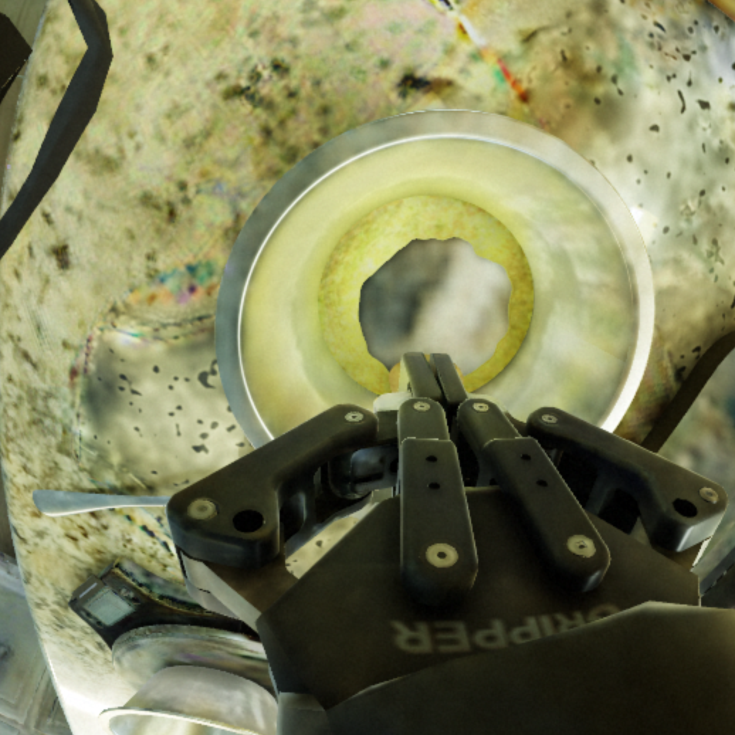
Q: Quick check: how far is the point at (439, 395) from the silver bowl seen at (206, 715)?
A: 22.3 centimeters
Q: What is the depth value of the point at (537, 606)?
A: 6.9 centimeters
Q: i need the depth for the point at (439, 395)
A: 13.5 centimeters
